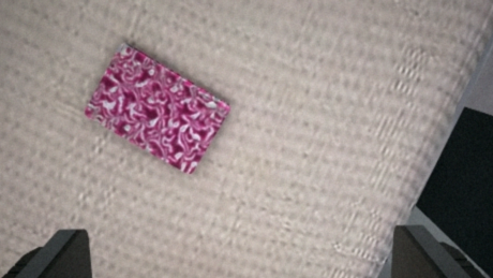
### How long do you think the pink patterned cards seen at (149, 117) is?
Roughly 8.7 centimeters

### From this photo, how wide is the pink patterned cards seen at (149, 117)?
Roughly 5.8 centimeters

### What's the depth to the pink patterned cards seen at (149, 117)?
Roughly 36.6 centimeters

